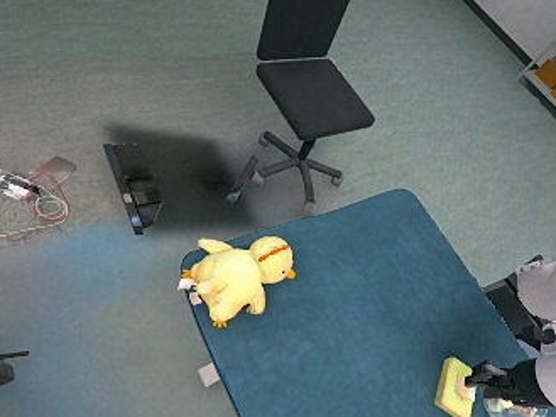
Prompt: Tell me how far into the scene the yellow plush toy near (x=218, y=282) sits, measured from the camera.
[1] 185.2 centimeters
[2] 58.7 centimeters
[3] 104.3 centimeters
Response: 2

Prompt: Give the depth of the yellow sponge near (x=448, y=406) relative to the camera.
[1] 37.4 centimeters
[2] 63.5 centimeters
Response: 2

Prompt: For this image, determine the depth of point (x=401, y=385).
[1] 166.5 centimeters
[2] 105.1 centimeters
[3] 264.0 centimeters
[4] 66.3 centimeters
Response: 4

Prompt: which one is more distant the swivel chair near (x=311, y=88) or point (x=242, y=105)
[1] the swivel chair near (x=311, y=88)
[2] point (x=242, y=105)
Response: 2

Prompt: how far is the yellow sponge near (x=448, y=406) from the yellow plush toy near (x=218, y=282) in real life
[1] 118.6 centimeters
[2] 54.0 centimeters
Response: 2

